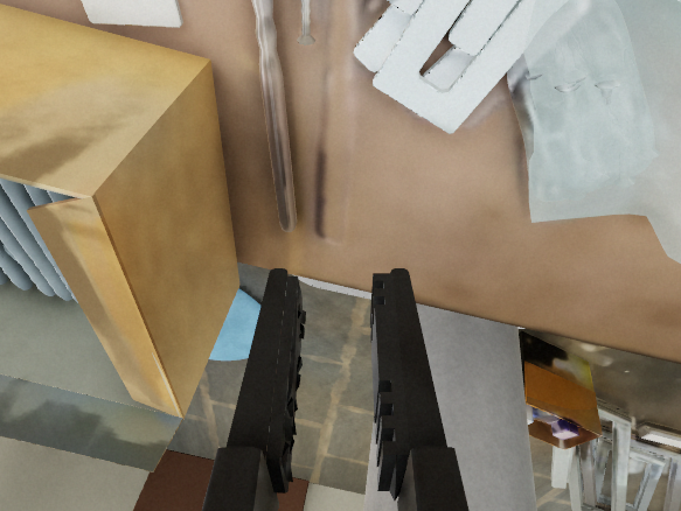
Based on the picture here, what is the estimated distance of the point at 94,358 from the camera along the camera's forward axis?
7.85 inches

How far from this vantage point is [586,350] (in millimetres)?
1445

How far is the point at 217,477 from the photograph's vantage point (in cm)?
6.0

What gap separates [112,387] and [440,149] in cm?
16.5

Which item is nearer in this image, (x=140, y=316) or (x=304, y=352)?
(x=140, y=316)

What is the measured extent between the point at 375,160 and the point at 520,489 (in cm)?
35.5

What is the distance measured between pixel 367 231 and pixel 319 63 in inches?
2.95

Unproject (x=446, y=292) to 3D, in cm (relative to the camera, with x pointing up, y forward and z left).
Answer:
(-1.8, 21.9, -5.2)

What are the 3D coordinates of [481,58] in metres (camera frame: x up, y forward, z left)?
(0.058, 0.134, -0.042)

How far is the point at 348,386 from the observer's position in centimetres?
187.6

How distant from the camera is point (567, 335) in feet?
0.745

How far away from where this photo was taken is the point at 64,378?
0.191 m

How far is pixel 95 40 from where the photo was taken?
149 mm

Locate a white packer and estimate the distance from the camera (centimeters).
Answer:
[453, 100], 14.4 centimeters

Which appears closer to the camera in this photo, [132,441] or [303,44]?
[303,44]

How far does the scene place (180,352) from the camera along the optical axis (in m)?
0.174

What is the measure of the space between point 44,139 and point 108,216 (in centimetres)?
2.5

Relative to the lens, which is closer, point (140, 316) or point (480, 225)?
point (140, 316)
